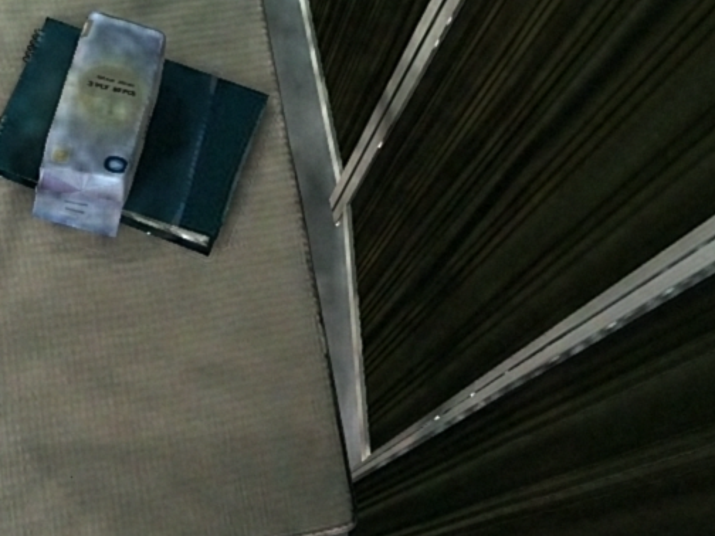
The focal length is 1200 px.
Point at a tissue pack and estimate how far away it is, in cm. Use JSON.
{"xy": [101, 99], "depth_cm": 136.8}
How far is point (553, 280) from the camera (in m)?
1.25
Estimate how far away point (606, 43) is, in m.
1.11
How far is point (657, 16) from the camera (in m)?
1.01
